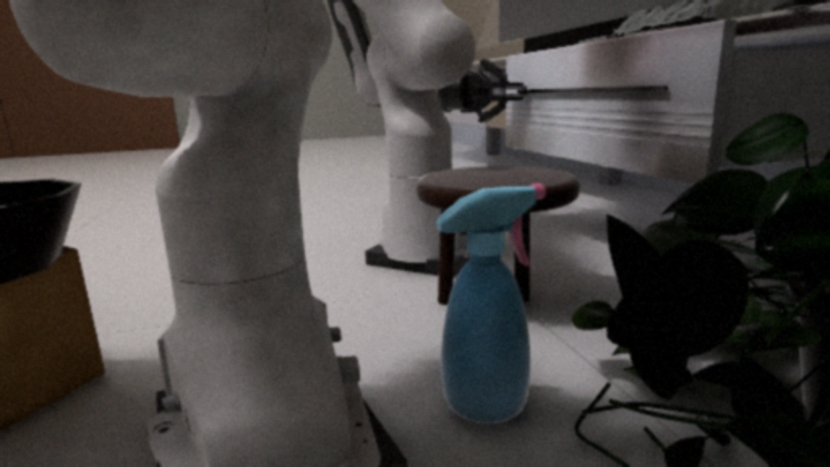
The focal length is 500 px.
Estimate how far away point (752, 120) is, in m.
0.62
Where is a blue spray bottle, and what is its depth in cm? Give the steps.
Location: (501, 362)
Edges: (485, 256), (485, 423)
Size in pixels = 423 − 256 = 167 px
Physical size ≈ 15.2 cm
Depth = focal length × physical size ÷ size in pixels = 500 × 15.2 ÷ 167 = 45.5 cm
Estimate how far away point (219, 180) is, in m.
0.36
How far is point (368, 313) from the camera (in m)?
0.71
